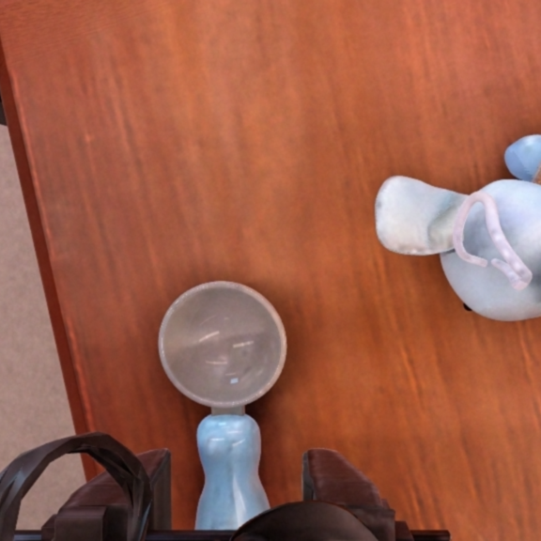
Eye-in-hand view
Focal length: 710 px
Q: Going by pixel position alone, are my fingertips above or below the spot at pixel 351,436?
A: below
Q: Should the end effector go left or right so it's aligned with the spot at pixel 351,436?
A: right
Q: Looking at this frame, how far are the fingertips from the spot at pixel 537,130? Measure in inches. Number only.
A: 5.2
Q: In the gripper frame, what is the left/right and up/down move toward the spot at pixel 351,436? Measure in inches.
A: 1.3 right; 0.4 up
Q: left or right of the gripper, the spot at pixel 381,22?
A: right
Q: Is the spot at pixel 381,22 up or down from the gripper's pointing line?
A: up
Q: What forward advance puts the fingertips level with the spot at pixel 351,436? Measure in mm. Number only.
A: 19
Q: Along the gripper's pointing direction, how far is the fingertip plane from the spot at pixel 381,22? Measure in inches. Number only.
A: 0.6
